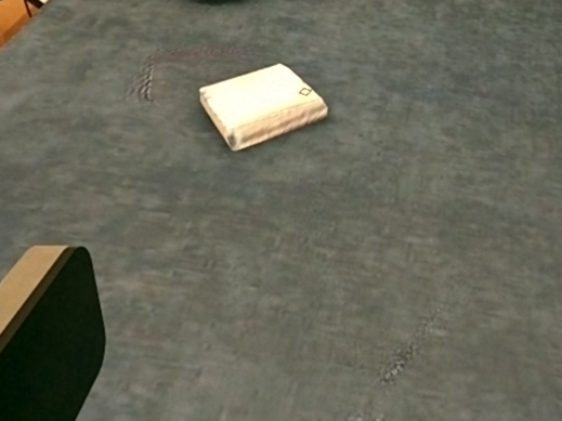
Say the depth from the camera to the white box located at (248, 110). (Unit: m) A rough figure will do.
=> 0.46
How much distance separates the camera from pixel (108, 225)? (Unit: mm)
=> 423
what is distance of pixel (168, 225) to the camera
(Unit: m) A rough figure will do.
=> 0.42
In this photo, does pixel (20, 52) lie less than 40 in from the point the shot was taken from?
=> yes
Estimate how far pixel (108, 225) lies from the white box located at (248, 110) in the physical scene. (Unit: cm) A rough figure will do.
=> 12
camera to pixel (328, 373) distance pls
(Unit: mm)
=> 342
